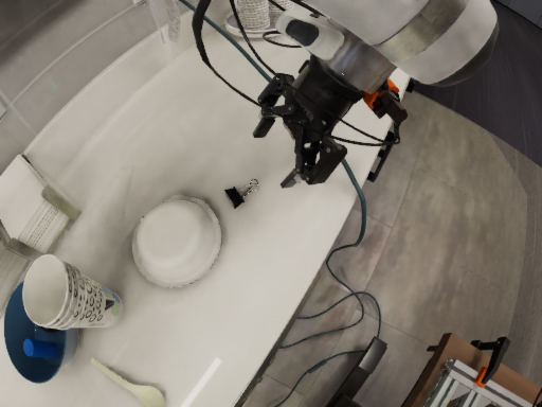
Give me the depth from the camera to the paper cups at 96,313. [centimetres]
29 centimeters

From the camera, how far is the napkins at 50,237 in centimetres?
40 centimeters

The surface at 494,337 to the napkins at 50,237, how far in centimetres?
183 centimeters

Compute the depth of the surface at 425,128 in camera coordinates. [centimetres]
162 centimeters

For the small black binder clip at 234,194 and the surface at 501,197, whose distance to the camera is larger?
The surface at 501,197

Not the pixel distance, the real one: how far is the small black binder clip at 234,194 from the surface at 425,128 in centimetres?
170 centimeters

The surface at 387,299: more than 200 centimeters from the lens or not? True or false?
False

